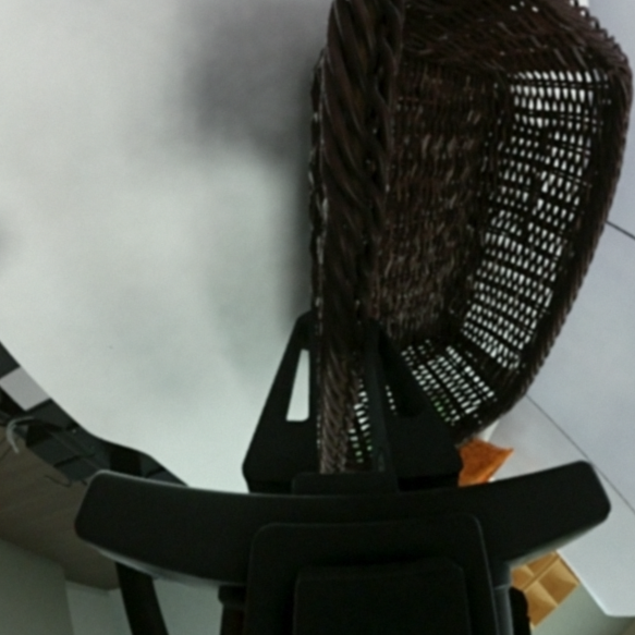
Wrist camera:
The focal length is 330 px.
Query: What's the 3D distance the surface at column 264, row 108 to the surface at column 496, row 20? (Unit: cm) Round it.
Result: 12
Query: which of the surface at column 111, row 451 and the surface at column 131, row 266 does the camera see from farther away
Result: surface at column 111, row 451
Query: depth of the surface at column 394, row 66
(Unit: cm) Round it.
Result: 6
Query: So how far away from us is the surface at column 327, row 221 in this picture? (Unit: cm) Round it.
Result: 8
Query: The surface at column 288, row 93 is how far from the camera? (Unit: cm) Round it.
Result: 14
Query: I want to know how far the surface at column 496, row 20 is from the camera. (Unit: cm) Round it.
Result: 8
